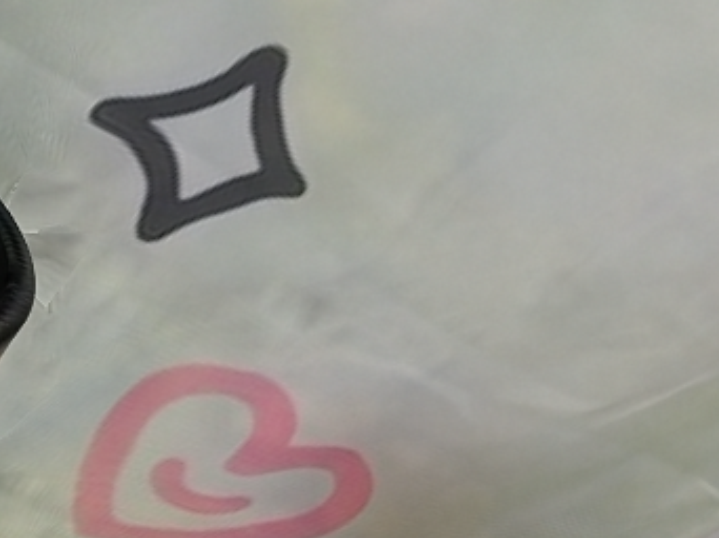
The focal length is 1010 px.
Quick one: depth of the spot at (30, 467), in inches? 15.0in
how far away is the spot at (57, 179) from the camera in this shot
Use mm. 292mm
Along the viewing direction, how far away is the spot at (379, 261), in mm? 351mm
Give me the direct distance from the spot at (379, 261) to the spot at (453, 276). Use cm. 2.8cm
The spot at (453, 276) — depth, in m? 0.360m
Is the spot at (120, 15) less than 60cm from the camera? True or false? true
